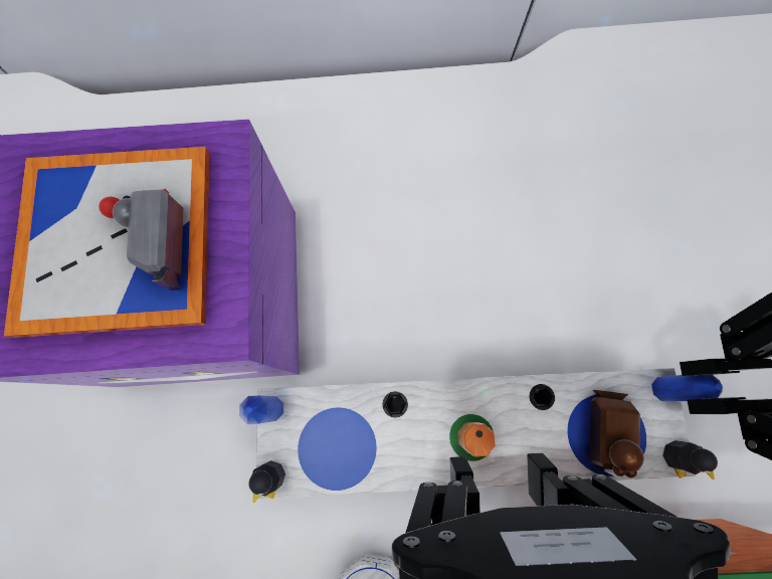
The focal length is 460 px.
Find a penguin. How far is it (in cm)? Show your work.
Pixel: (678, 460)
Opposite edges: (663, 457), (717, 464)
Span in the image = √((717 - 663)² + (464 - 457)²) = 54 px
Real span ≈ 2.7 cm
Depth = focal length · real span / span in the image = 460 · 2.7 / 54 = 23.0 cm
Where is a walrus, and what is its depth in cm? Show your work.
Pixel: (616, 419)
Opposite edges: (616, 476), (618, 393)
Span in the image = √((618 - 616)² + (476 - 393)²) = 83 px
Real span ≈ 4.4 cm
Depth = focal length · real span / span in the image = 460 · 4.4 / 83 = 24.4 cm
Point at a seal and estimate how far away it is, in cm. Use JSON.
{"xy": [152, 224], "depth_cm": 17.8}
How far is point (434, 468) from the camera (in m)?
0.242
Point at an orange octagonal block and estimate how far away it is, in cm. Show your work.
Pixel: (484, 440)
Opposite edges: (476, 422), (476, 456)
Span in the image = 456 - 422 = 34 px
Real span ≈ 1.6 cm
Depth = focal length · real span / span in the image = 460 · 1.6 / 34 = 21.6 cm
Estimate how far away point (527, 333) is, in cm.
30.2
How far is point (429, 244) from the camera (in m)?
0.317
